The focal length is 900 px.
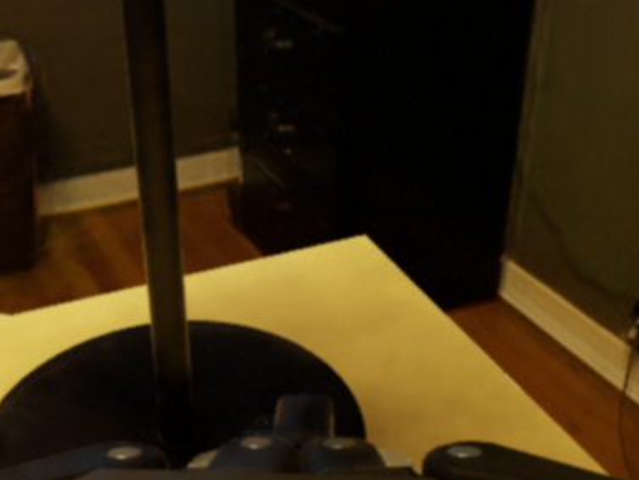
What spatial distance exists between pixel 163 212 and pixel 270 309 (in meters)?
0.163

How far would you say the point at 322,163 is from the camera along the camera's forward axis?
1.990m

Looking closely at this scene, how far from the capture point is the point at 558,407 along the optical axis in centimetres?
198.2

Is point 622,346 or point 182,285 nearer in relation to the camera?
point 182,285

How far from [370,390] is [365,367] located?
0.015 metres

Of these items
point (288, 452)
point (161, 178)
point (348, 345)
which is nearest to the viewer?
point (288, 452)

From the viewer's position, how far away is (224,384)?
0.297m

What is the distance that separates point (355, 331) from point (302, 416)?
0.714 feet

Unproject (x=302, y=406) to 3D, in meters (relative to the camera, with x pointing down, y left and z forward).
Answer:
(0.030, 0.003, 0.164)

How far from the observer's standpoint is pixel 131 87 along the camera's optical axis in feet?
0.705

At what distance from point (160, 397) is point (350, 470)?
0.541 feet

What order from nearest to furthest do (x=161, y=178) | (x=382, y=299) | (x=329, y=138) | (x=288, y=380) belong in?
(x=161, y=178), (x=288, y=380), (x=382, y=299), (x=329, y=138)

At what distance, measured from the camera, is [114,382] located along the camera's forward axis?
0.298 m

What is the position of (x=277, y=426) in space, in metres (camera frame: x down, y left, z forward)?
(0.032, 0.007, 0.153)

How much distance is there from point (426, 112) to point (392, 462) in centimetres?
184.5

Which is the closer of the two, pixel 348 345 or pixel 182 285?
pixel 182 285

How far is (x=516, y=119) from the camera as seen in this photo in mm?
2077

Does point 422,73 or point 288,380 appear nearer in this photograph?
point 288,380

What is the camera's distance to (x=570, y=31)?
2010 mm

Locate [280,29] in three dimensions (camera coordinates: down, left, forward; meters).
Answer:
(-0.478, 0.089, 2.039)

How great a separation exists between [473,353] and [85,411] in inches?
6.13

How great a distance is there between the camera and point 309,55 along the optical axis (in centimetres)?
193.5

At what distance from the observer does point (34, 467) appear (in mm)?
121
